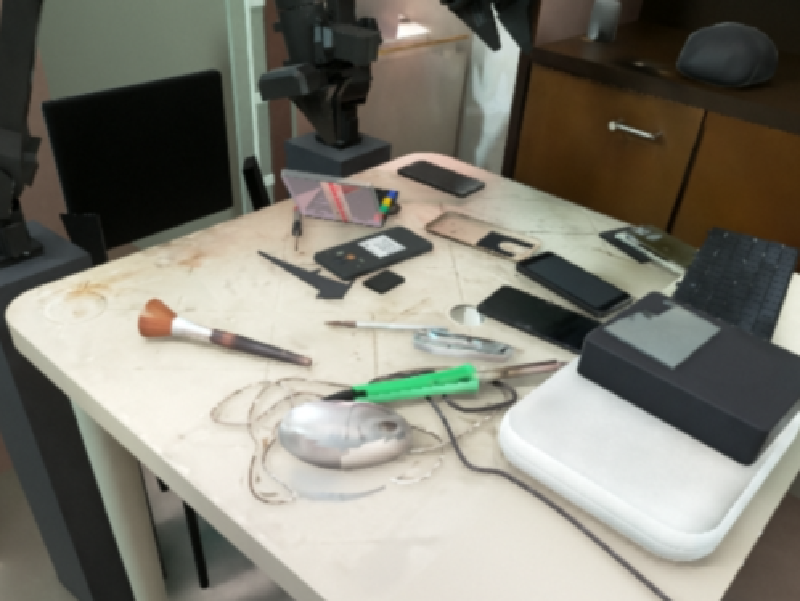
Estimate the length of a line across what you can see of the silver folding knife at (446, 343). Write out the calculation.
Physical size ≈ 11.6 cm
Edge pixels: (411, 338), (513, 355)
Size in the image = √((513 − 411)² + (355 − 338)²) = 103 px
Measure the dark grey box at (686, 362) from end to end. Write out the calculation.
Physical size ≈ 18.8 cm
Edge pixels: (608, 319), (791, 420)
Size in the image = √((791 − 608)² + (420 − 319)²) = 209 px
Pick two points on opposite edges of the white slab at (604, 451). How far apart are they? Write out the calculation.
Physical size ≈ 22.6 cm
Edge pixels: (501, 425), (756, 491)
Size in the image = √((756 − 501)² + (491 − 425)²) = 263 px
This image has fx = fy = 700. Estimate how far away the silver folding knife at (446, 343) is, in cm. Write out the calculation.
Depth = focal length × physical size ÷ size in the image = 700 × 11.6 ÷ 103 = 78.8 cm
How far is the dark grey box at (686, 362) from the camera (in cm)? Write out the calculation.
Depth = focal length × physical size ÷ size in the image = 700 × 18.8 ÷ 209 = 63.0 cm
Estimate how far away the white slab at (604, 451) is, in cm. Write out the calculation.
Depth = focal length × physical size ÷ size in the image = 700 × 22.6 ÷ 263 = 60.2 cm
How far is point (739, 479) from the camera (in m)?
0.605
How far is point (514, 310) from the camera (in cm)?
86.0
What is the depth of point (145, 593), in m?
1.123
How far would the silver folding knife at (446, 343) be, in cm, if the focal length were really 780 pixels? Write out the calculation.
Depth = focal length × physical size ÷ size in the image = 780 × 11.6 ÷ 103 = 87.8 cm
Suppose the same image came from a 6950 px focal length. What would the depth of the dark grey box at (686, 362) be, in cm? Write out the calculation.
Depth = focal length × physical size ÷ size in the image = 6950 × 18.8 ÷ 209 = 625.2 cm
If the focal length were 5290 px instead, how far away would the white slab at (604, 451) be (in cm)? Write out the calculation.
Depth = focal length × physical size ÷ size in the image = 5290 × 22.6 ÷ 263 = 454.6 cm
